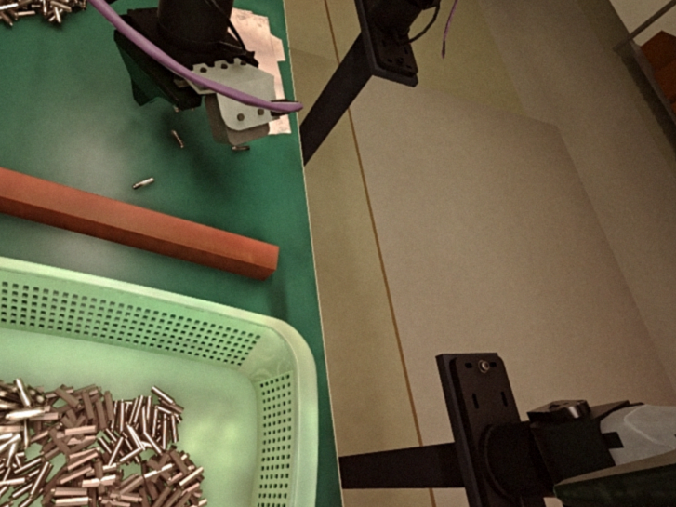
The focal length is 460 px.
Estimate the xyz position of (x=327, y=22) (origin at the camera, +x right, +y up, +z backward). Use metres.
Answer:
(-0.044, 1.001, -1.926)

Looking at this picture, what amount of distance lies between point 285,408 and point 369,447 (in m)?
0.97

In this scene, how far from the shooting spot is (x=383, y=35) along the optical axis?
2.257 ft

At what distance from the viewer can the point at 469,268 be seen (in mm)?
1697

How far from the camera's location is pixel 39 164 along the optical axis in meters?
0.40

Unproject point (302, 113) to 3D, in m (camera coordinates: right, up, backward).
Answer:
(-0.128, 0.510, -1.628)

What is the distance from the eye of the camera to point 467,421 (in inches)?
18.57

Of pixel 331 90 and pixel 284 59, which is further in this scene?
pixel 331 90

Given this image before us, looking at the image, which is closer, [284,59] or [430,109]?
[284,59]

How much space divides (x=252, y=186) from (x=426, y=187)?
136.1 centimetres

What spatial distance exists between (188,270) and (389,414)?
1014mm

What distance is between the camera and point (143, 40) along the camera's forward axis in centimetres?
23.7

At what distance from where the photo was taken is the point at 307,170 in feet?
5.01

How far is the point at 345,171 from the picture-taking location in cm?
160.7

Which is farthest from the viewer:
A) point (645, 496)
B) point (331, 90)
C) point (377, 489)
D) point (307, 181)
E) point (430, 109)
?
point (430, 109)

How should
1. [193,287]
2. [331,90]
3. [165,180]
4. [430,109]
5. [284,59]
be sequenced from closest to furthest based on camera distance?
[193,287], [165,180], [284,59], [331,90], [430,109]

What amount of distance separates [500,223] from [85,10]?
170.0 cm

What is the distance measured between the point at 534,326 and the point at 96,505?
1664 mm

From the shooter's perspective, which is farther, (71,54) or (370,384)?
(370,384)

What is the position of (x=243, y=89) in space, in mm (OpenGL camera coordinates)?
(-73, 126, -342)

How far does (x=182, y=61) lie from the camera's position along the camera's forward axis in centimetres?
34.9

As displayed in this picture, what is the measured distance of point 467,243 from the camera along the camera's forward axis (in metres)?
1.75

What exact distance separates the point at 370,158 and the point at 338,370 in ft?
2.61
